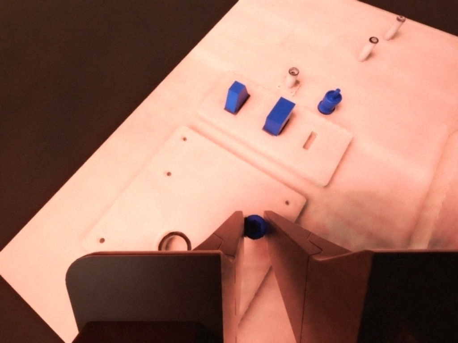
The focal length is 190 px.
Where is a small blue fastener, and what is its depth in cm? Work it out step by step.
Pixel: (258, 231)
Edge pixels: (255, 214), (255, 239)
Size in the image = 239 - 214 = 25 px
True size ≈ 1.3 cm
Distance = focal length · true size / size in the image = 190 · 1.3 / 25 = 9.9 cm
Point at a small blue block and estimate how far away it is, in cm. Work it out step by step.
Pixel: (239, 92)
Edge pixels: (225, 108), (244, 84)
Size in the image = √((244 - 225)² + (108 - 84)²) = 31 px
True size ≈ 2.3 cm
Distance = focal length · true size / size in the image = 190 · 2.3 / 31 = 14.1 cm
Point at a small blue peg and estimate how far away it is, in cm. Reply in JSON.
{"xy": [331, 98], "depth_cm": 15.4}
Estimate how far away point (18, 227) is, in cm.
14.9
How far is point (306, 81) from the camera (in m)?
0.177
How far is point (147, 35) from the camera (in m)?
0.210
